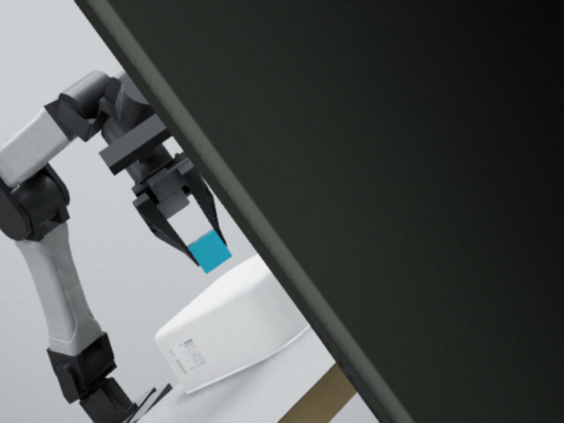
Prompt: Distance of the blue cube located at column 206, row 252 from the lens (m)?
Response: 2.191 meters

Prompt: Distance of the white box located at column 209, row 329 from the lens (m)?
Response: 2.290 meters

Prompt: Distance of pixel column 552, row 370 from the lens (m)?
Response: 1.015 meters

Prompt: Distance of pixel column 68, row 269 from the lens (m)?
Response: 2.482 meters

Prompt: Distance of pixel column 218, row 232 from the lens (m)?
Response: 2.196 meters

Prompt: Distance of pixel column 269, row 248 from the lens (m)?
Response: 0.916 meters

Prompt: What is the distance between the camera and pixel column 536, row 172 (m)?
Response: 1.087 meters

